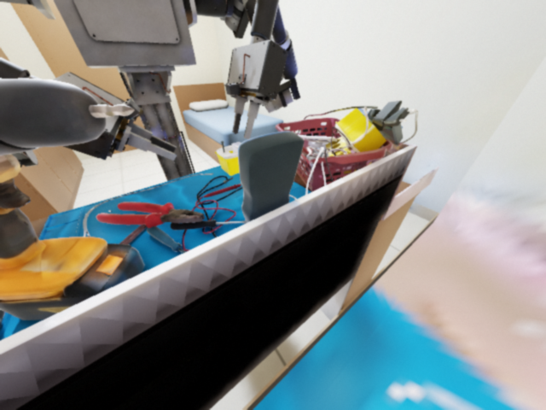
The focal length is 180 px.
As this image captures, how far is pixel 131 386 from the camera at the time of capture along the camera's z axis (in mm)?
217

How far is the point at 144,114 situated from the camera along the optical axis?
826 mm

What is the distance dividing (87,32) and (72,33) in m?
0.03

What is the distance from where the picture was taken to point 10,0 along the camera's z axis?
0.44 metres

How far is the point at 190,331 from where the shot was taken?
0.771ft

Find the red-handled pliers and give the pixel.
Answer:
(153, 220)

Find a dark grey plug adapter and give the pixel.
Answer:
[383,120]

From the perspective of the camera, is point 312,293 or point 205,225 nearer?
point 205,225

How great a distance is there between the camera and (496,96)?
3.388 feet

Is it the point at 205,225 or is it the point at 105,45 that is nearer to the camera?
the point at 205,225

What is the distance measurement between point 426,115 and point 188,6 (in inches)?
61.65

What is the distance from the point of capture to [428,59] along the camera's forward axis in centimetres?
119.5

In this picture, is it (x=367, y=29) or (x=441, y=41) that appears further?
(x=367, y=29)

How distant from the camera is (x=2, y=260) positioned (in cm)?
16.7

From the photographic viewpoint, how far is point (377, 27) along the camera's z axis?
1.35 meters

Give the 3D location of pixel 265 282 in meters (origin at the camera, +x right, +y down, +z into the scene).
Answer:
(-0.012, 0.125, 0.292)

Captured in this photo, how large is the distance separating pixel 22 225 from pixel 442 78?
6.150 feet

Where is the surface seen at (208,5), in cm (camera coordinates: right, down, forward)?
(-21.8, -67.3, 61.0)

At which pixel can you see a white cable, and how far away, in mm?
(85, 226), 309 mm

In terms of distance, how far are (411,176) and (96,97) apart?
1913 mm
